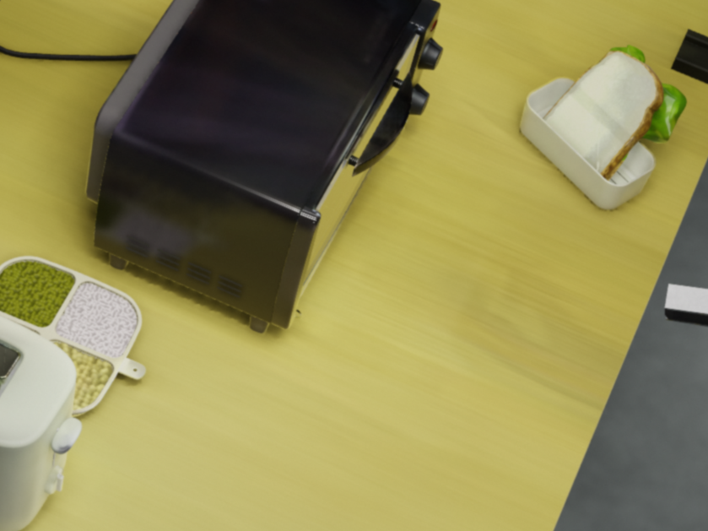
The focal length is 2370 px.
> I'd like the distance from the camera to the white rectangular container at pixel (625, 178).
The camera is 8.7 ft from the white rectangular container at pixel (625, 178).
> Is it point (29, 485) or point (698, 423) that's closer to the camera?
Point (29, 485) sits closer.
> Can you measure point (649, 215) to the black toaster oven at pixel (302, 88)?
Somewhere around 1.6 ft.
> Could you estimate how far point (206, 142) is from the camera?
Estimated at 7.6 ft.
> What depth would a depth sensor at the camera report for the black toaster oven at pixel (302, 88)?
The depth is 7.8 ft.
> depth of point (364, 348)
Looks like 8.1 ft.
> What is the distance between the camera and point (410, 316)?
Close to 8.2 ft.
